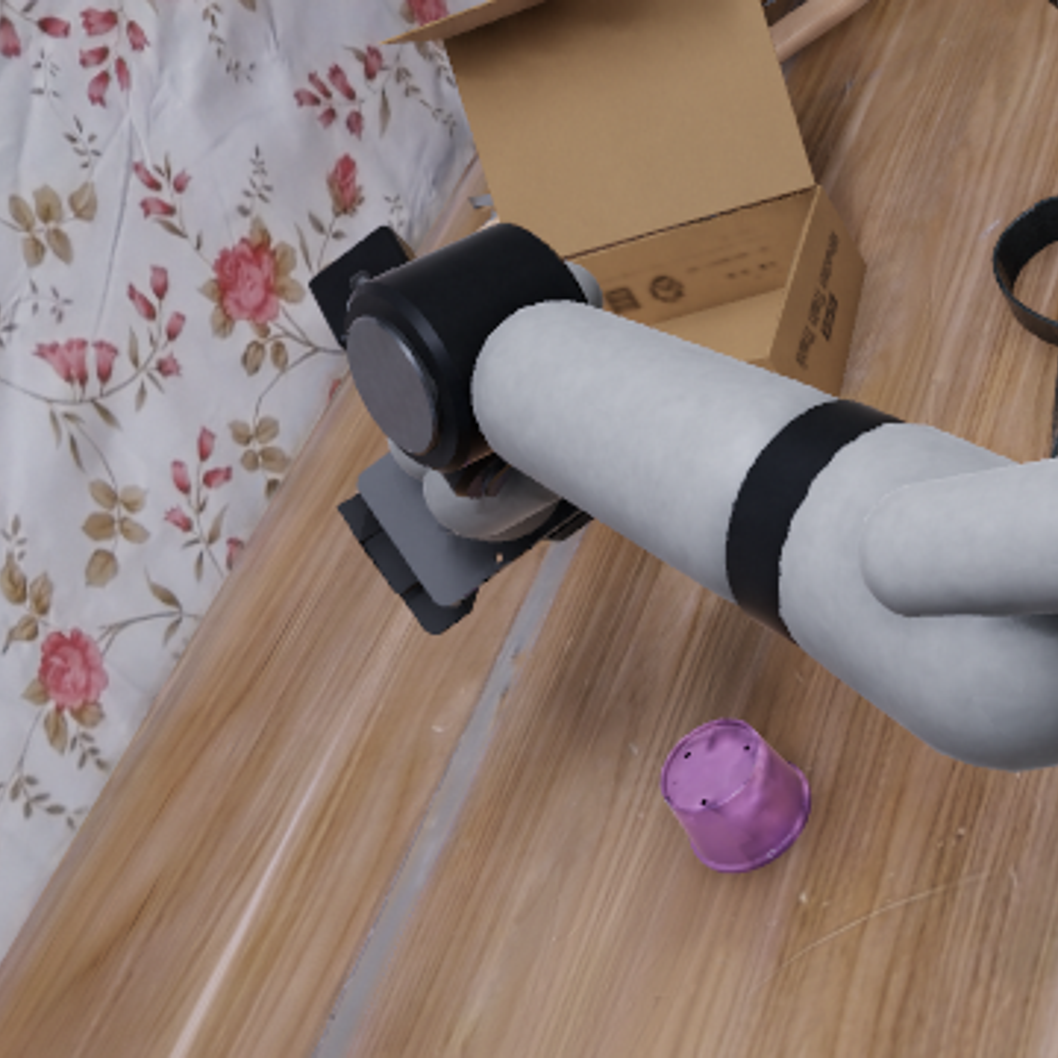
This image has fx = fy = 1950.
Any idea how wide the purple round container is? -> 0.068 meters.
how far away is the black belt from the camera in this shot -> 1.029 meters.
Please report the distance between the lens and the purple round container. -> 0.835 meters.
